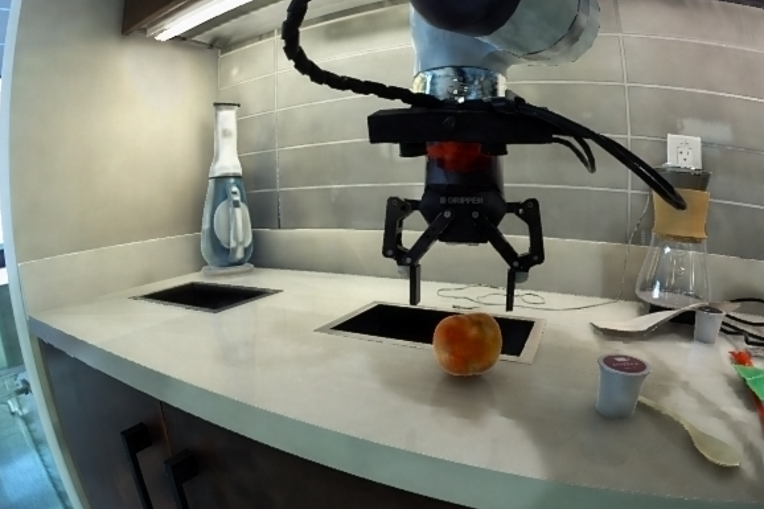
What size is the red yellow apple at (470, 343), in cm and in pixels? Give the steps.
True size ≈ 6.7 cm
Edge pixels: (433, 348), (502, 340)
Apparent size = √((502 - 433)² + (348 - 340)²) = 69 px
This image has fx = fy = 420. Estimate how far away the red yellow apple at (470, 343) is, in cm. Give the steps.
Distance from the camera = focal length · true size / apparent size = 420 · 6.7 / 69 = 40.8 cm
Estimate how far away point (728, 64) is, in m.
0.481
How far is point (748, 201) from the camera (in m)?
0.530
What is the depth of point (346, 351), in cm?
49.8
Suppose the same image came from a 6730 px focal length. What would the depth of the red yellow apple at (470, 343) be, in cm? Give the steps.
Distance from the camera = focal length · true size / apparent size = 6730 · 6.7 / 69 = 653.5 cm
